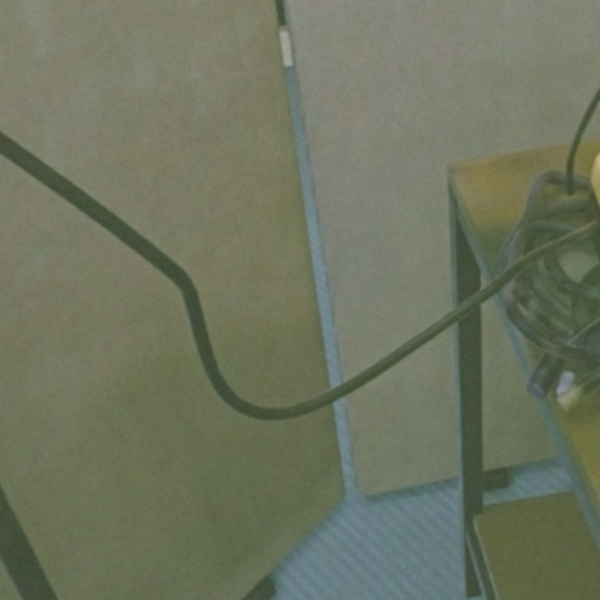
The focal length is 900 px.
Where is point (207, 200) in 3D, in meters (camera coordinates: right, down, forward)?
(-0.083, -0.091, 0.802)

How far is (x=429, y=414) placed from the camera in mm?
1108

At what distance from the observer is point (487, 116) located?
2.833 feet

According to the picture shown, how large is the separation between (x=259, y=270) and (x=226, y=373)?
0.11 m

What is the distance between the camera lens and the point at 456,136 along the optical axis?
34.38 inches

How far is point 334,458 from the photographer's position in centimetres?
112.9

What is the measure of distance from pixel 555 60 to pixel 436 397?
0.44 metres

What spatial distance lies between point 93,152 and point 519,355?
355mm

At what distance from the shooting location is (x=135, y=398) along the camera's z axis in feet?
2.73

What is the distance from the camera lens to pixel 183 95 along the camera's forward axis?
0.74 metres

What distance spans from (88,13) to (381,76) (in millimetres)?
292

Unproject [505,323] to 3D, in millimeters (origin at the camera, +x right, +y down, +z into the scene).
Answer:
(144, 15, 626)

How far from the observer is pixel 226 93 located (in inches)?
30.33

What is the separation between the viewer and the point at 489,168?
714mm

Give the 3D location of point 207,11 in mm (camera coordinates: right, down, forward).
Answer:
(-76, -237, 721)

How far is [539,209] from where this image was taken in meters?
0.62
